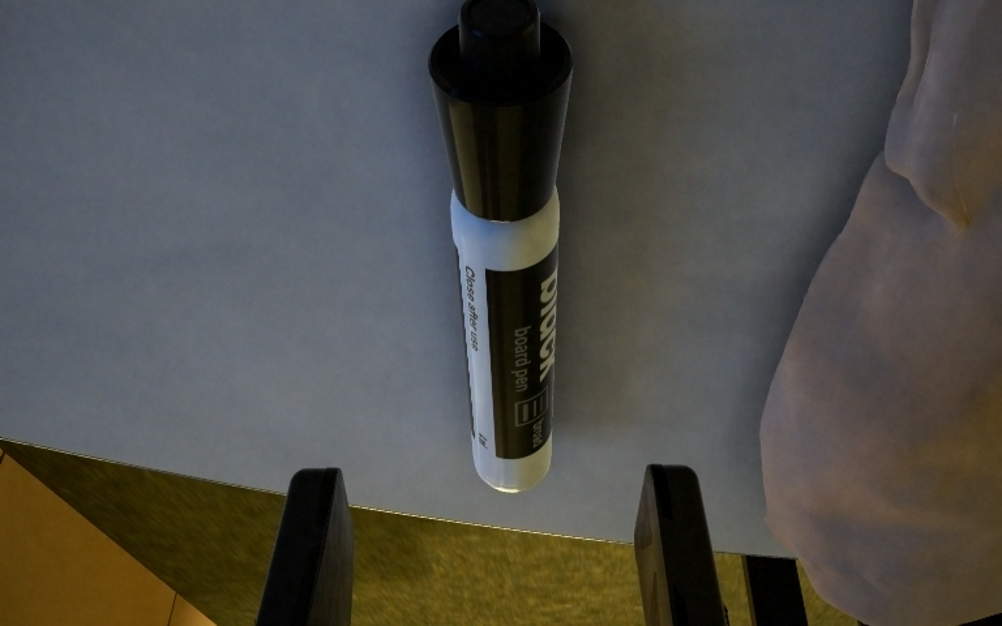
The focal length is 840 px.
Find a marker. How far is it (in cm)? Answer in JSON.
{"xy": [500, 296], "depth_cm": 13.7}
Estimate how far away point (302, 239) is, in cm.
15.4
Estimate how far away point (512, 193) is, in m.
0.119
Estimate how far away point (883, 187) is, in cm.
12.9
